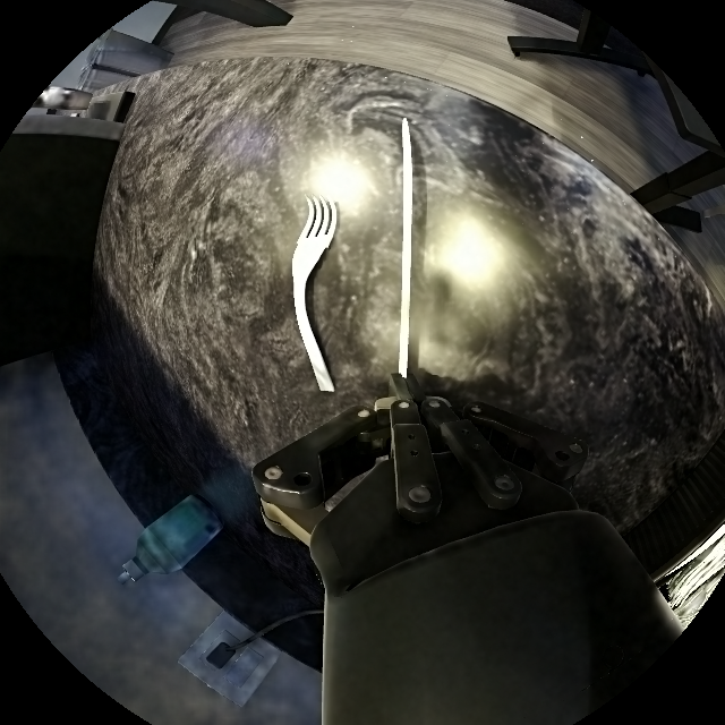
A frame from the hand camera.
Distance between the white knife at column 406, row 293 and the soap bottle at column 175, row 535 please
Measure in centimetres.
The distance is about 42 centimetres.
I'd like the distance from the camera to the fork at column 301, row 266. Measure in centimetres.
About 19 centimetres.
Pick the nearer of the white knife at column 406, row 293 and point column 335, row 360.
Should be the white knife at column 406, row 293.
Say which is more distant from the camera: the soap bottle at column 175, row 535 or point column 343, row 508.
The soap bottle at column 175, row 535, by depth.
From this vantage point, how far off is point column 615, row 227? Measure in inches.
Roughly 4 inches from the viewpoint.
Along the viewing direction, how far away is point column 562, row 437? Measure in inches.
4 inches.
